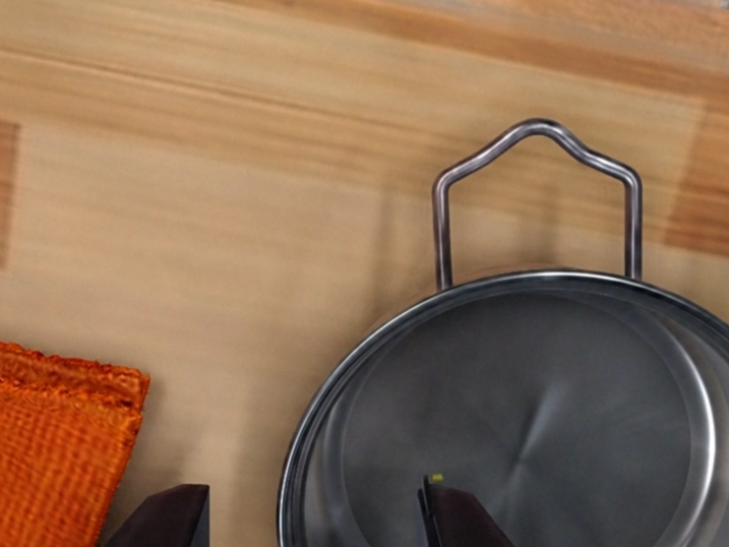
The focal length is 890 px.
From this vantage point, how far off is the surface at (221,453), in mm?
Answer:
196 mm
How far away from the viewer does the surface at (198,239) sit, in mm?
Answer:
184 mm
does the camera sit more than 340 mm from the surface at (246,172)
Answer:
no
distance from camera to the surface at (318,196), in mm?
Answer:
182 mm
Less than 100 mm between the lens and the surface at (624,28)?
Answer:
no
